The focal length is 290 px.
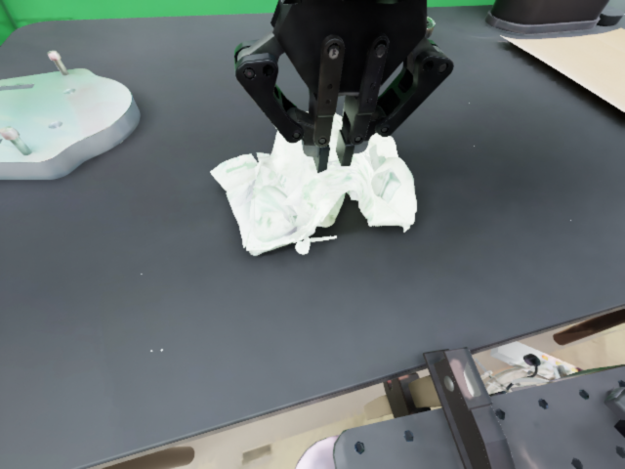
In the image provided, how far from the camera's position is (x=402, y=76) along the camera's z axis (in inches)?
7.55

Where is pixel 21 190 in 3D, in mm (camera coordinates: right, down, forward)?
(-278, -43, 274)

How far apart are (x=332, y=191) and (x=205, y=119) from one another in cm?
23.8

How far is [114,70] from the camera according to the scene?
0.418 meters

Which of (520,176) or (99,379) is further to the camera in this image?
(520,176)

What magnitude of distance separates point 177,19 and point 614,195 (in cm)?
73.1

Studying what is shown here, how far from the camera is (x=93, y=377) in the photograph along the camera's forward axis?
0.183m

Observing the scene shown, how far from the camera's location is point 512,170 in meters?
0.325

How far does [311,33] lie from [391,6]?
42 mm

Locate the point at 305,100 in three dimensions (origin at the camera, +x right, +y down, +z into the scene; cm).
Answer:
(-1.0, -18.5, 39.4)

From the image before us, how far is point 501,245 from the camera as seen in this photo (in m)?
0.261

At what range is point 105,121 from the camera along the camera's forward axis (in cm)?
30.7

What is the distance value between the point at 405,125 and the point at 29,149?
0.404 meters

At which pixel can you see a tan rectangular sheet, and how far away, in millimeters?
[600,70], 491 millimeters

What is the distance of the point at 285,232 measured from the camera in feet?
0.753

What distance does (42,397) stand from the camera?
0.576ft

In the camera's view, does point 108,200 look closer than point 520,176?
Yes

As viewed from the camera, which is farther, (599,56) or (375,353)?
(599,56)

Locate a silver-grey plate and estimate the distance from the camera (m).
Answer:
[38,111], 0.313 m
